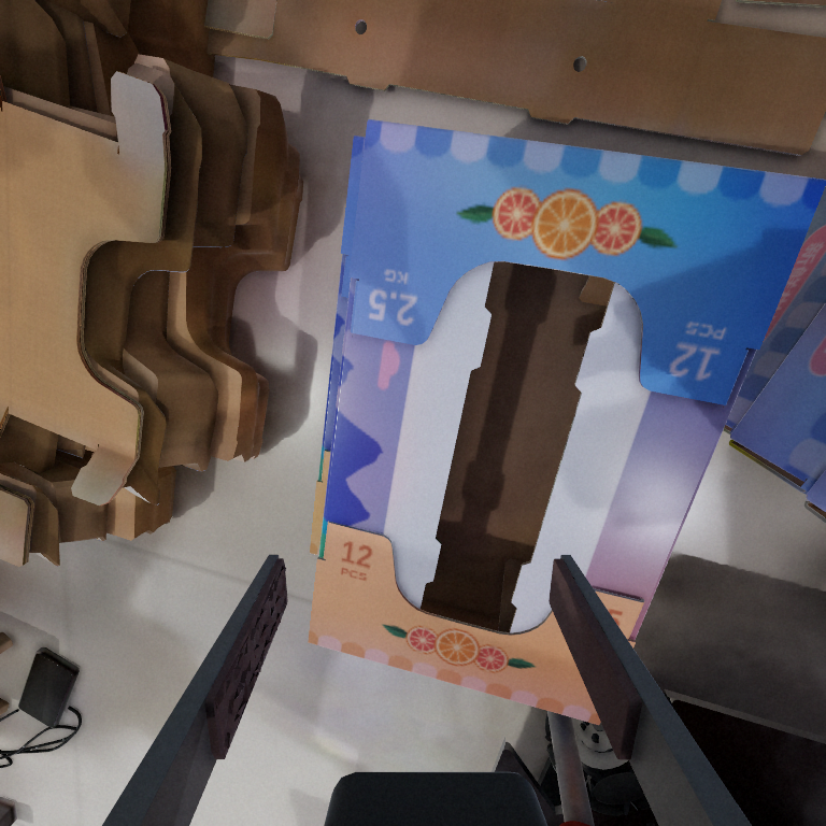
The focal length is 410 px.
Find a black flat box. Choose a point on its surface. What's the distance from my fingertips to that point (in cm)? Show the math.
Where the fingertips would meet: pixel (419, 580), depth ≈ 15.0 cm
Black flat box: pixel (39, 686), depth ≈ 72.0 cm
Forward = object depth - fingertip depth = 72.0 - 15.0 = 57.0 cm
Right of the fingertips ≈ -65.5 cm
Down from the fingertips ≈ 41.7 cm
Total distance = sqrt(forward^2 + right^2 + down^2) = sqrt(57.0^2 + (-65.5)^2 + 41.7^2) = 96.3 cm
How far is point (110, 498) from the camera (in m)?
0.354
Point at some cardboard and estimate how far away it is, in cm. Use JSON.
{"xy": [42, 217], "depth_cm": 31.2}
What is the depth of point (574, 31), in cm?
35.3
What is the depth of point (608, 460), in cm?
27.5
